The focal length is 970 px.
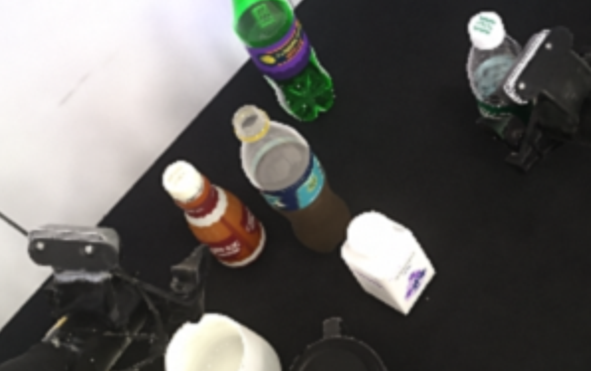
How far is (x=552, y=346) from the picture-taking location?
90.5cm

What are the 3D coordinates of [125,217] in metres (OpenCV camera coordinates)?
(-0.195, 0.037, 1.133)

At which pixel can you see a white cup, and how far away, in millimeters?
(235,368), 970 millimeters

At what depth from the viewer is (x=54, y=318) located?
82.1cm

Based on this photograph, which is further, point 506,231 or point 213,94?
point 213,94

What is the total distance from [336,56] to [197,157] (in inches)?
7.92

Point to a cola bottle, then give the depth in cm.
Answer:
(322,231), 98.2 cm

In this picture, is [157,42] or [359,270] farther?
[157,42]

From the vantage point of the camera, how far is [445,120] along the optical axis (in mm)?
1052

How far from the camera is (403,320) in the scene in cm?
96.6

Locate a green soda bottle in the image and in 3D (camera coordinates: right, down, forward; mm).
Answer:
(282, 30), at (-13, -154, 967)

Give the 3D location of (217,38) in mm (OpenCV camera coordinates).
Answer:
(-90, -170, 1127)

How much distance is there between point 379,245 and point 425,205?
0.517 ft

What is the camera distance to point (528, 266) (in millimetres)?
947

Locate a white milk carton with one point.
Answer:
[393,260]

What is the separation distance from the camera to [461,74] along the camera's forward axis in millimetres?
1072

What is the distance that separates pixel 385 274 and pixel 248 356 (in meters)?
0.150

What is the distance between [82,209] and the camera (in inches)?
43.93

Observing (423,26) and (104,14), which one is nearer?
(104,14)

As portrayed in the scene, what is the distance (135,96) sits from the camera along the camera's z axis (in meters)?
1.083

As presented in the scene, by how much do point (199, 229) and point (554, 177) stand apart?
1.196 feet

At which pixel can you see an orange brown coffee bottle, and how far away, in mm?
(213, 223), 970 mm
